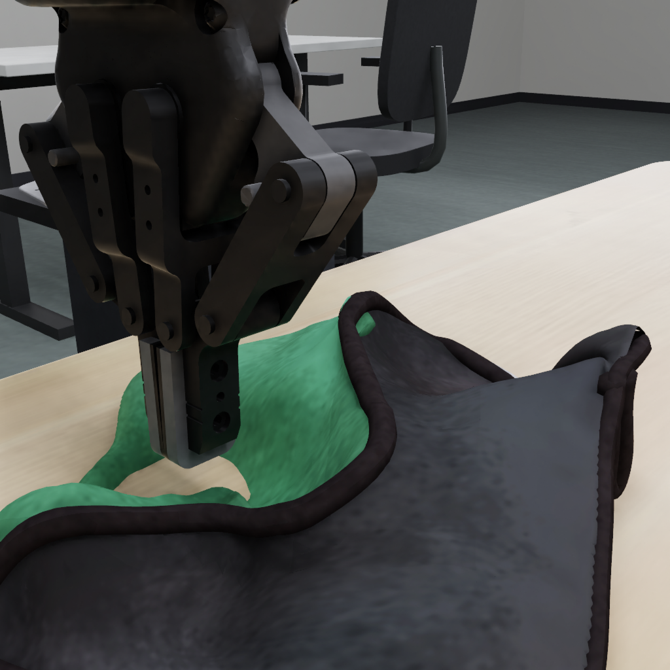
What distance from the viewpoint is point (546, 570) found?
0.200 m

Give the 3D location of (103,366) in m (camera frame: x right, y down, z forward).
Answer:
(-0.100, 0.013, 0.376)

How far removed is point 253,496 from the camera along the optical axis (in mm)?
275

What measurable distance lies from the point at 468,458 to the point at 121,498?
9.2 centimetres

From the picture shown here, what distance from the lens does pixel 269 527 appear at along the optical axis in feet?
0.700

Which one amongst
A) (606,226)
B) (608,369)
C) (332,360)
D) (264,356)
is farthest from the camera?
(606,226)

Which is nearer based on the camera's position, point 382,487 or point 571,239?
point 382,487

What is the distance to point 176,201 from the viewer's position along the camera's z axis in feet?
0.706

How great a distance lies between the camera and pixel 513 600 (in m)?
0.193

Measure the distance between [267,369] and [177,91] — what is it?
0.120m

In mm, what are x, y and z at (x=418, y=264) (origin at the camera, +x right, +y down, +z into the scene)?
(49, -41, 509)

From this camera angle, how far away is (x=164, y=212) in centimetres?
21.4

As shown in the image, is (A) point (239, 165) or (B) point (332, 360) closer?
(A) point (239, 165)

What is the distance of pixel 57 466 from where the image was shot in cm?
29.6

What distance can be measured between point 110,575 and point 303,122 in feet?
0.389

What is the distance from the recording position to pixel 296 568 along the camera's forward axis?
8.21 inches

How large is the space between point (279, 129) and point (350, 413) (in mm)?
92

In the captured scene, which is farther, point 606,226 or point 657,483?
point 606,226

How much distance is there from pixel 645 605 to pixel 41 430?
21.4 centimetres

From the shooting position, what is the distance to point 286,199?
0.187 meters

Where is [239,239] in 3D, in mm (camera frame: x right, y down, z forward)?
(-22, -22, 203)

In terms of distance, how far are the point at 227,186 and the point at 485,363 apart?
0.137 m

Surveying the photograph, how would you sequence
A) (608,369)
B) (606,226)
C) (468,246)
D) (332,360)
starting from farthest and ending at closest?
1. (606,226)
2. (468,246)
3. (332,360)
4. (608,369)
